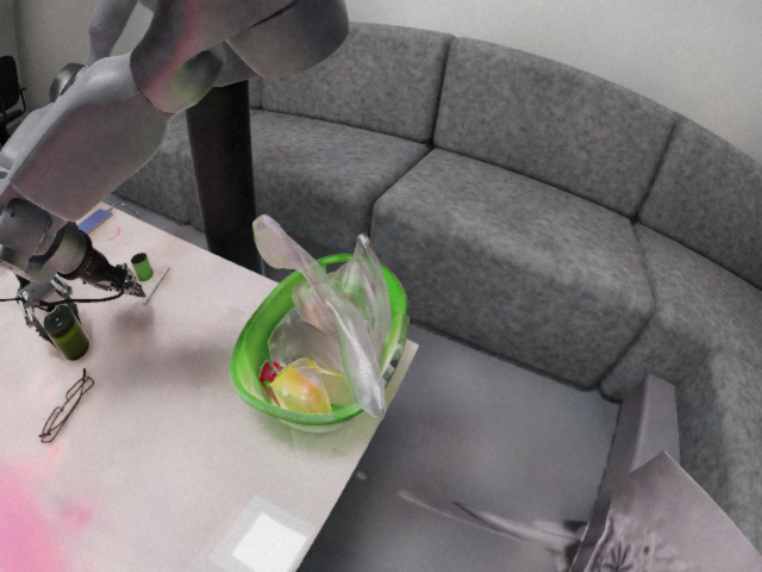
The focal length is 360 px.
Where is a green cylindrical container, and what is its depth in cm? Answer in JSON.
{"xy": [143, 262], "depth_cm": 57.8}
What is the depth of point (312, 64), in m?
0.223
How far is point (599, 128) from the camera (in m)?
1.018
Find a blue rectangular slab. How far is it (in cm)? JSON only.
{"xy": [98, 221], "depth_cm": 72.1}
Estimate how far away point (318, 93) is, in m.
1.405
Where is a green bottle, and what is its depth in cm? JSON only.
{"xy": [56, 328], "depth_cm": 39.3}
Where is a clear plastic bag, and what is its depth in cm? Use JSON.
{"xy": [358, 285], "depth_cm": 41.8}
